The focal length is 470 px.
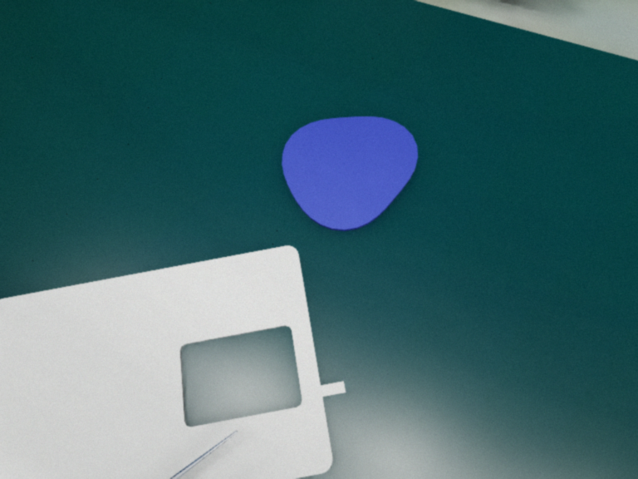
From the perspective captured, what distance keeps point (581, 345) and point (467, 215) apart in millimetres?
41

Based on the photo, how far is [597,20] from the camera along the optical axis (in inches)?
5.73

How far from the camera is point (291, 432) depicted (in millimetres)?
108

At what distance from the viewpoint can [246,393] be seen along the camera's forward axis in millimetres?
113

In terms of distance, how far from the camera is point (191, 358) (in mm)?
117

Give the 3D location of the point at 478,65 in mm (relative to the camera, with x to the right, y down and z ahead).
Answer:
(48, -53, 142)

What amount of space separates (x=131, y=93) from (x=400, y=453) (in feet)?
0.421

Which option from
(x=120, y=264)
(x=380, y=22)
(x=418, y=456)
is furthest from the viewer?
(x=380, y=22)

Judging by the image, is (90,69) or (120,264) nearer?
(120,264)

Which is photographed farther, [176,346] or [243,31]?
[243,31]

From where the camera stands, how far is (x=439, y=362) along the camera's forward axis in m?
0.113

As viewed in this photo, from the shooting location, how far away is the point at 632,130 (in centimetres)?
13.1

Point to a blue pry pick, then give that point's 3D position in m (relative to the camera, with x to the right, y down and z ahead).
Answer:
(365, 163), at (0.013, -0.021, 0.130)

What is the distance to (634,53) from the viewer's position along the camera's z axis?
0.460 ft

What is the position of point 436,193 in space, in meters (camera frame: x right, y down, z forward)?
(0.032, -0.013, 0.128)

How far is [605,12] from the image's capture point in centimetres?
14.6

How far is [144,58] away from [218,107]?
0.033 meters
